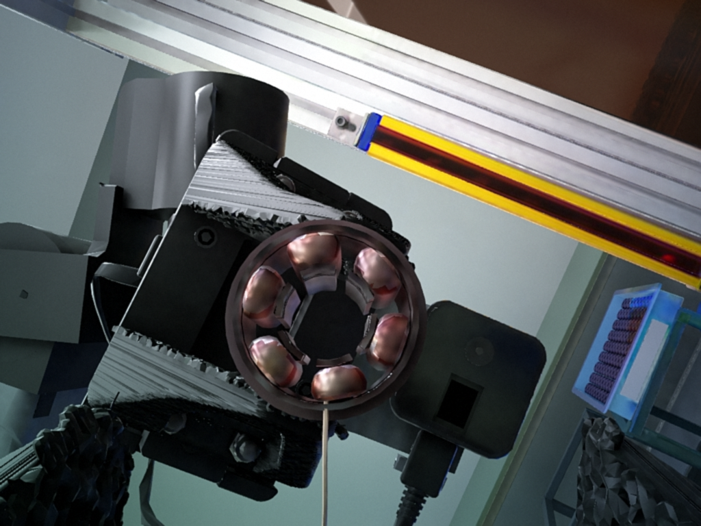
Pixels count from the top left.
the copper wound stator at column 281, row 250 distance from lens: 4.8 inches
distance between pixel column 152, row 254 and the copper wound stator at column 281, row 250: 4.8 inches
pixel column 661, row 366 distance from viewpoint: 66.2 inches
